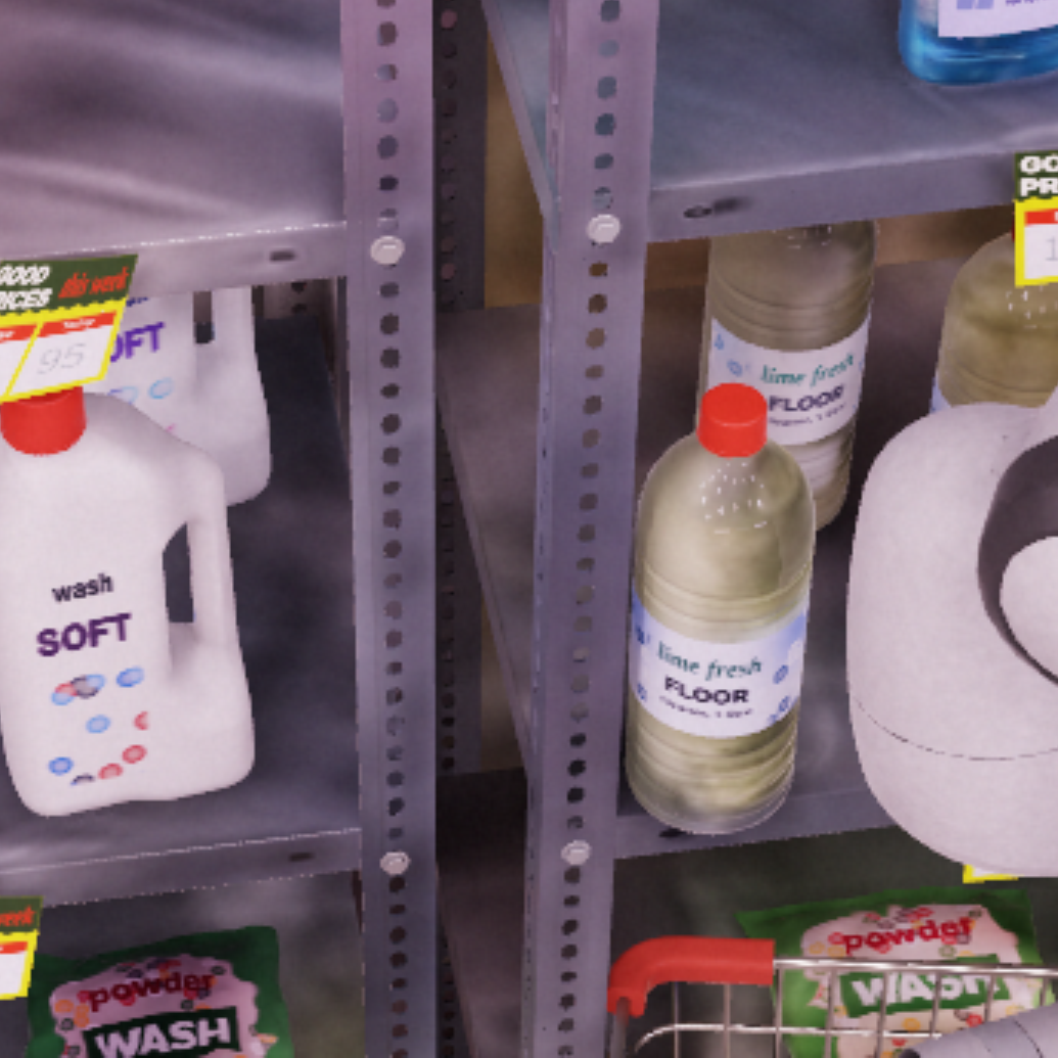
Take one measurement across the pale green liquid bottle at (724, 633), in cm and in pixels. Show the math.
Physical size ≈ 7.9 cm
Edge pixels: (632, 627), (806, 640)
Size in pixels = √((806 - 632)² + (640 - 627)²) = 174 px
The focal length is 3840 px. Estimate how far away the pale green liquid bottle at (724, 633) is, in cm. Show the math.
Distance = focal length × physical size / size in pixels = 3840 × 7.9 / 174 = 174.3 cm
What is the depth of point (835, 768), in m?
1.852
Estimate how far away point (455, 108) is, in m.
2.024
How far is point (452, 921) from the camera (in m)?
2.286
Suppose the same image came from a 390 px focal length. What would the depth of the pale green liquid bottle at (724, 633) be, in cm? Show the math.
Distance = focal length × physical size / size in pixels = 390 × 7.9 / 174 = 17.7 cm
